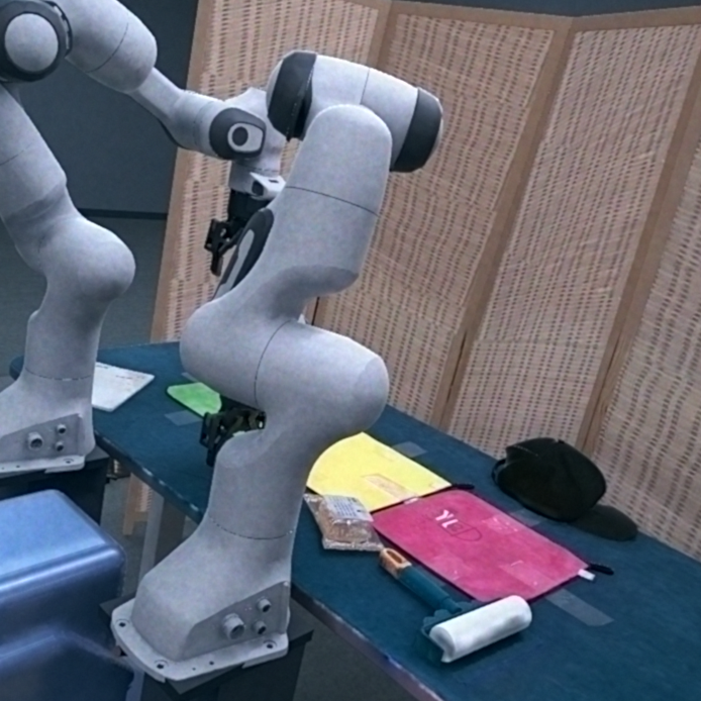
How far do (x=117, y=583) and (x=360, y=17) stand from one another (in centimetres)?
166.4

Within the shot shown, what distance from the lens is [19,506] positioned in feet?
3.416

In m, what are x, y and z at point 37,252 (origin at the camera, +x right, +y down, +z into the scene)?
(-0.476, -0.150, 1.137)

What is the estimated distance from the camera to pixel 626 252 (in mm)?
1590

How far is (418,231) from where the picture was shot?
212.5cm

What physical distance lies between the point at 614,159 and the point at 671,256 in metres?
0.262

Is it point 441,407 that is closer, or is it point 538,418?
point 538,418

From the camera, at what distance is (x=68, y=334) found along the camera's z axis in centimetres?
115.9

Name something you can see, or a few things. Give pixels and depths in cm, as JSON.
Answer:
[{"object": "pink towel", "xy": [535, 565], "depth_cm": 125.4}, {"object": "clear bagged package", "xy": [332, 511], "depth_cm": 119.9}, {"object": "black cap", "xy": [567, 487], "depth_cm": 143.9}]

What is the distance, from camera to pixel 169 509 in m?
1.823

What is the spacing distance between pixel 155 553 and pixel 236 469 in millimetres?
1104

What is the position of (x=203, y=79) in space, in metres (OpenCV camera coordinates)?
(-0.391, -0.720, 1.995)

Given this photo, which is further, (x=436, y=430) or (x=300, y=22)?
(x=300, y=22)

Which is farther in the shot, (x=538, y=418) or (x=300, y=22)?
(x=300, y=22)

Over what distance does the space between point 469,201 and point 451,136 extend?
182 mm

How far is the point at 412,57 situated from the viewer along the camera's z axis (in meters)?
2.077

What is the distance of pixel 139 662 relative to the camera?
83.8cm

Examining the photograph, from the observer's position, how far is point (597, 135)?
1698 mm
